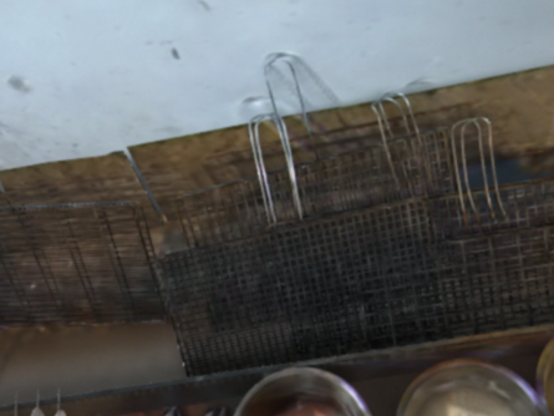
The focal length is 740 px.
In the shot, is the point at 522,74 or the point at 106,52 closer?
the point at 106,52

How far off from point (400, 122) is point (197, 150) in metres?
0.300

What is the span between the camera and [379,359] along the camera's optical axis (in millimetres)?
847

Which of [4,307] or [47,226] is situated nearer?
[47,226]

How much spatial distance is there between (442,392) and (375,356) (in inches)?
3.62

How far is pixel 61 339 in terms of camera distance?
1176 millimetres

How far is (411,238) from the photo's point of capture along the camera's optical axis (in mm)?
1034

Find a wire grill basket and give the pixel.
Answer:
[341, 216]

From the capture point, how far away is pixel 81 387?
113.5 centimetres

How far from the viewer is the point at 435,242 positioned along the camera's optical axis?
1036 mm

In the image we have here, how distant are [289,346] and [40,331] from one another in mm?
406

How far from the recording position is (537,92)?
3.471ft

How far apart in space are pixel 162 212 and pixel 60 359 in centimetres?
28.8

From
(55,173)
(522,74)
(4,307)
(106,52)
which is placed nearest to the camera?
(106,52)

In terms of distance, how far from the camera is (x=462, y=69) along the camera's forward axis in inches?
39.29

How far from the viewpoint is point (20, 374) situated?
1.160 m

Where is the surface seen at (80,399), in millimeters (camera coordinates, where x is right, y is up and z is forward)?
(-230, -223, 864)

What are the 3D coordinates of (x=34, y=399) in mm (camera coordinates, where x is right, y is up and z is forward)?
(-374, -295, 1139)
